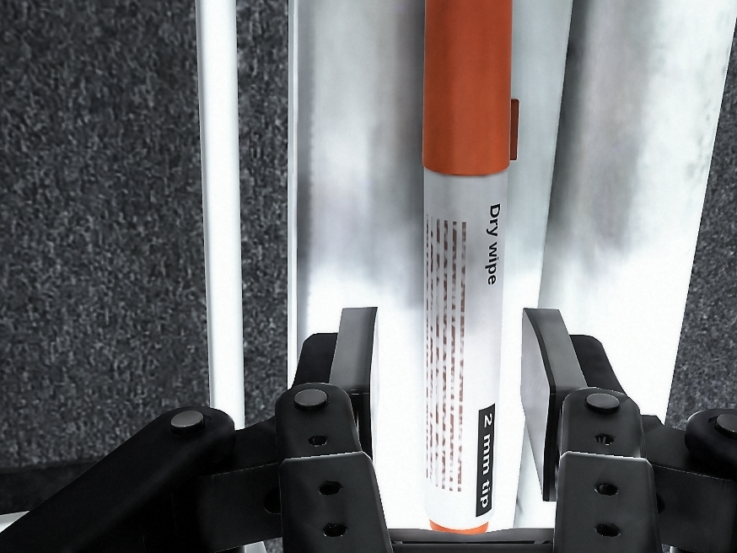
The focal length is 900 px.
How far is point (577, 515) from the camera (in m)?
0.11
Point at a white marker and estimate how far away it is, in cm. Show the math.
Location: (456, 455)
Endpoints: (424, 350), (500, 350)
Apparent span = 500 - 424 = 76 px
Physical span ~ 1.8 cm
Distance = focal length * physical span / apparent span = 900 * 1.8 / 76 = 21.3 cm
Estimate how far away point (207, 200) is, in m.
0.81
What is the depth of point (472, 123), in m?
0.18
